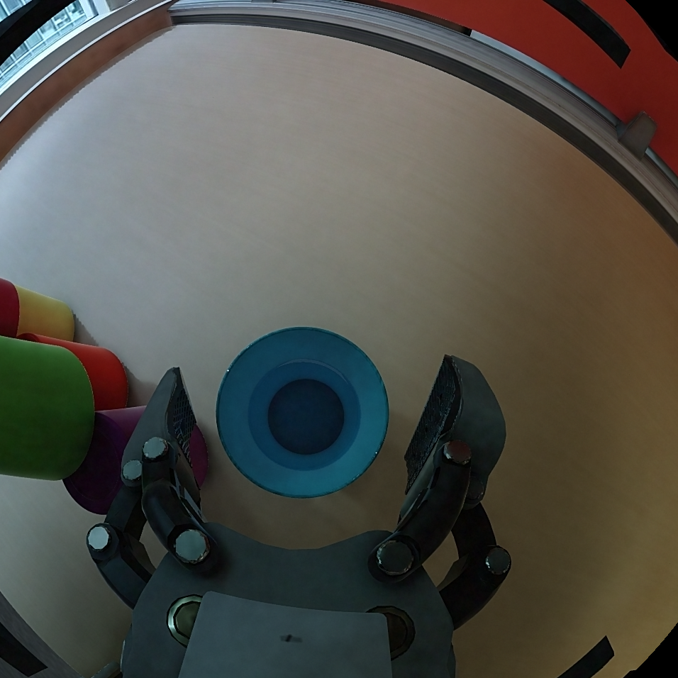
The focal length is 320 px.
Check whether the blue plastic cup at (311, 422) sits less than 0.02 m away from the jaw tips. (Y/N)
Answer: N.
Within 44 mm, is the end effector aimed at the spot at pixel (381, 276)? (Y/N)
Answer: N.
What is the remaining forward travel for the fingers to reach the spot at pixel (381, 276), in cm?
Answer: 12.1 cm.
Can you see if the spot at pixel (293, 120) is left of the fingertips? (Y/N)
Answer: Y.
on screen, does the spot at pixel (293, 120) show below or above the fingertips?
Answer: Above.
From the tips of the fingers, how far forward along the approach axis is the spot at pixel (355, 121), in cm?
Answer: 27.9 cm.
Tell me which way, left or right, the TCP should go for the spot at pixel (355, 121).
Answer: Right.
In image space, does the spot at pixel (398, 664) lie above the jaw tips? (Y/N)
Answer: N.
